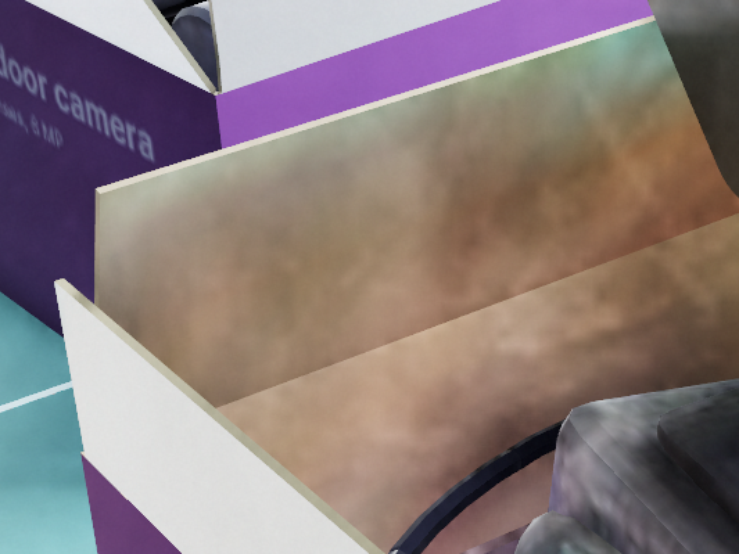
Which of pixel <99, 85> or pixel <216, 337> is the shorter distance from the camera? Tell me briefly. Of pixel <99, 85> and pixel <216, 337>, the shallower in depth is pixel <216, 337>.
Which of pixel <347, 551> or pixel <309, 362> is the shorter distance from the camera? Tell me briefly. Of pixel <347, 551> and pixel <309, 362>, the shallower in depth is pixel <347, 551>.
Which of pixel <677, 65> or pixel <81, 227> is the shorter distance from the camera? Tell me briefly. Of pixel <677, 65> and pixel <81, 227>, the shallower in depth is pixel <677, 65>.
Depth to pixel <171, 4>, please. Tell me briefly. From the viewpoint of this photo, pixel <171, 4> is 60.7 cm away.
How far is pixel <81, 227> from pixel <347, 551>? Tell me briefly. The distance of pixel <81, 227> from pixel <347, 551> is about 34.6 cm.
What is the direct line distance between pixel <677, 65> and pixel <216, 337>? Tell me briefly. Taking depth into account, pixel <677, 65> and pixel <216, 337> are 9.4 cm apart.
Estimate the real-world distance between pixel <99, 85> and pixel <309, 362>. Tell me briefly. The real-world distance between pixel <99, 85> and pixel <309, 362> is approximately 20.3 cm.
